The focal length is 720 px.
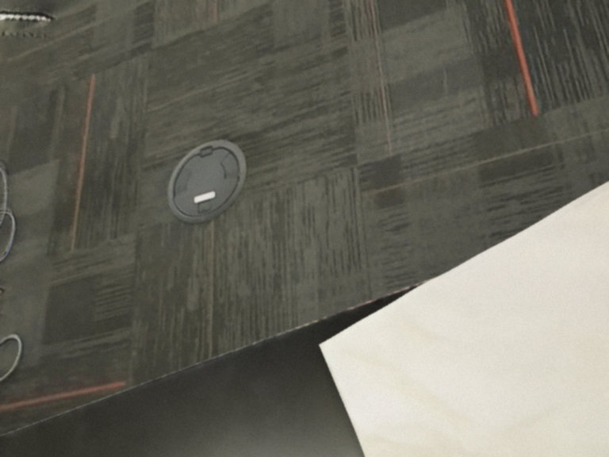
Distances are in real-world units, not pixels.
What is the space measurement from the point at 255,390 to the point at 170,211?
4.966 feet

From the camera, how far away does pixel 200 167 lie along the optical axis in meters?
1.84

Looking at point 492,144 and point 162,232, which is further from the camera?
point 162,232

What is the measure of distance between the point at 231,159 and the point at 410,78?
48.3 cm

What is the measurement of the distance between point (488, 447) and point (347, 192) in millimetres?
1329

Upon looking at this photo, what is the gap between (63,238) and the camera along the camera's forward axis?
1.96 meters

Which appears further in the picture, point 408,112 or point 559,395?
point 408,112

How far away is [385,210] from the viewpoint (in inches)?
60.83

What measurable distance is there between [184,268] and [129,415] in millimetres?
1360

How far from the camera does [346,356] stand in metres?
0.34

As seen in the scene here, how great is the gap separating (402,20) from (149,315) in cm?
94.4

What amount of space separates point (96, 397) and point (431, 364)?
1.50m

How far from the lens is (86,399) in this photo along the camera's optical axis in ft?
5.53

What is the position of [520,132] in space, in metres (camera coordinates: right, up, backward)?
(0.448, 0.200, -1.483)

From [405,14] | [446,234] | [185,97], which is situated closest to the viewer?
[446,234]

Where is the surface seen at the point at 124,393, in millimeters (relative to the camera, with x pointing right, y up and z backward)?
(-97, -89, -387)

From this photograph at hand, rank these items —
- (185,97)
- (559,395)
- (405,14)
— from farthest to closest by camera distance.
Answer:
(185,97) → (405,14) → (559,395)

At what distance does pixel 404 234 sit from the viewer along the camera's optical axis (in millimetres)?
1501

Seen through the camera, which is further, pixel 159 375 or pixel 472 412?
pixel 159 375

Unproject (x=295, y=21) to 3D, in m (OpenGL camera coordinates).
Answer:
(-0.025, 0.557, -1.924)

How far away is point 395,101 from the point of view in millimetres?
1659

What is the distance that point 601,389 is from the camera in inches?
11.12

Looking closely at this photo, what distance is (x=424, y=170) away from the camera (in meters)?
1.54
